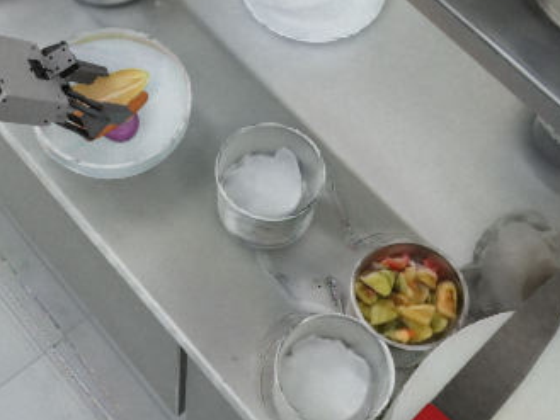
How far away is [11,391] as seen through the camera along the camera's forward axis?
78.78 inches

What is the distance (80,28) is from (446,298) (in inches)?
22.78

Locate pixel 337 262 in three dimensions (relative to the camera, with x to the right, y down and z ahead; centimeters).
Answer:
(6.6, 6.1, 125.5)

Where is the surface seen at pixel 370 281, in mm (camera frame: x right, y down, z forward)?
(95, 76, 1162)

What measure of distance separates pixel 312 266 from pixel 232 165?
0.492ft

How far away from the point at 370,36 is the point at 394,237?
0.283m

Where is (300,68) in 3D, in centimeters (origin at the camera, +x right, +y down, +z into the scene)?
(2.6, -18.0, 136.3)

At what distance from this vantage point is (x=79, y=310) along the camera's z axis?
2081 mm

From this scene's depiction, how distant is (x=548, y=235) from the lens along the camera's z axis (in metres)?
1.259

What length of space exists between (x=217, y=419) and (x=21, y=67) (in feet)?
2.257

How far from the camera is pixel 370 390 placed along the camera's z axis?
1.189 metres

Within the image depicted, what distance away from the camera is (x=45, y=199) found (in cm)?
162.8

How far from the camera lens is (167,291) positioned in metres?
1.220

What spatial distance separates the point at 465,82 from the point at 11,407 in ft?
3.603

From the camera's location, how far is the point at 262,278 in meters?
1.238

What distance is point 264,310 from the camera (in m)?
1.221

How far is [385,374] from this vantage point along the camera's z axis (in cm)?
113.6
